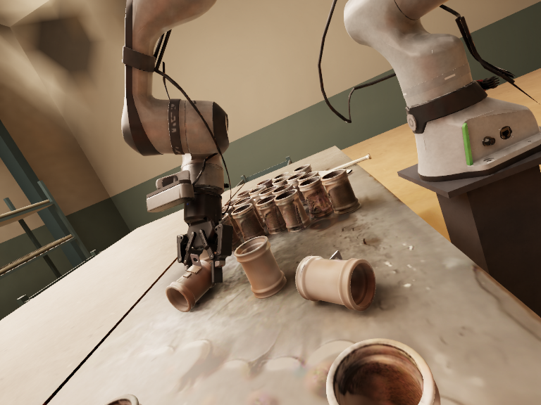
* **the spot at 330,294 z-depth:** 13 in
* **the head tube near 180,290 observed depth:** 19 in
* **the spot at 332,293 depth from viewpoint:** 13 in
* **the spot at 520,259 camera range:** 22 in
* **the spot at 396,50-the spot at 313,278 closer to camera:** the spot at 313,278
* **depth to the spot at 520,257:** 22 in
* **the spot at 520,257 to the head tube near 180,290 straight line:** 26 in
* **point-to-point distance the spot at 520,259–the spot at 396,50:** 19 in
